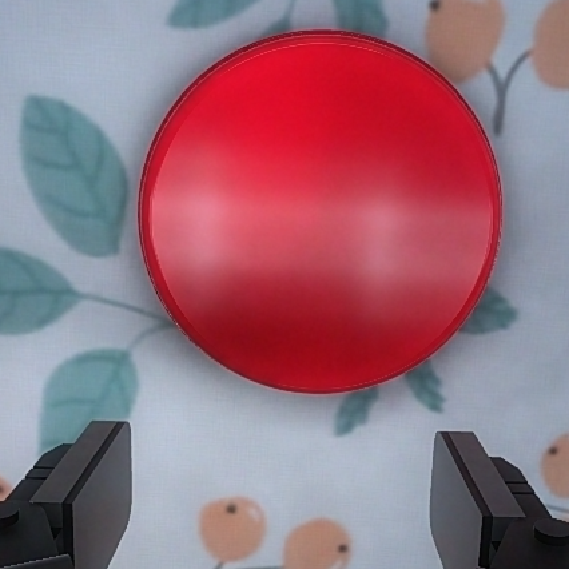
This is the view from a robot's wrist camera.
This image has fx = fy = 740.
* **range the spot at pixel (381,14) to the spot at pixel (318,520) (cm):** 14.5
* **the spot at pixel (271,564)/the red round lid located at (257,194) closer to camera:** red round lid located at (257,194)
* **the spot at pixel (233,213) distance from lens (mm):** 190
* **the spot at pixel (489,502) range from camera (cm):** 11.5
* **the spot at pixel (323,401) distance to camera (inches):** 8.5
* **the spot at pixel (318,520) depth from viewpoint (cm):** 22.3
